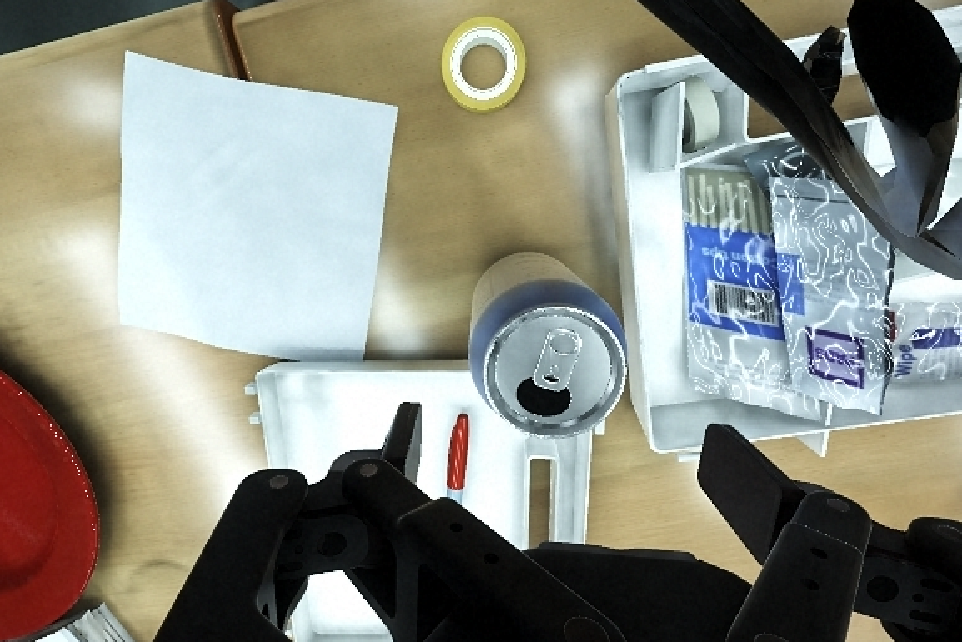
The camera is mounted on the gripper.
Q1. Would a 20 cm advance of the TCP along its approach vector fall short of the clear packet located at (852, 359)? Answer yes or no.
A1. no

Q2. Distance, please: fingertips to the white sheet located at (219, 154). Round it. Answer in a sentence.
A2. The gap between the jaw tips and the white sheet located at (219, 154) is about 25 cm.

Q3. Given the gripper's current pointing direction, how far ahead of the fingertips is the yellow tape roll located at (454, 57)? Round it. Answer in a sentence.
A3. The fingertips would come level with the yellow tape roll located at (454, 57) after a forward move of 12 cm.

Q4. Please check if the fingers are aligned to the drink can within 3 cm. Answer yes or no.
A4. yes

Q5. How far the fingers are from the spot at pixel (290, 305)? Round it. Reply in plain English.
A5. Distance from the fingertips to the spot at pixel (290, 305): 20 cm.

Q6. Find the depth of the spot at pixel (626, 434). Round it. Answer in a sentence.
A6. The distance between the lens and the spot at pixel (626, 434) is 31 cm.

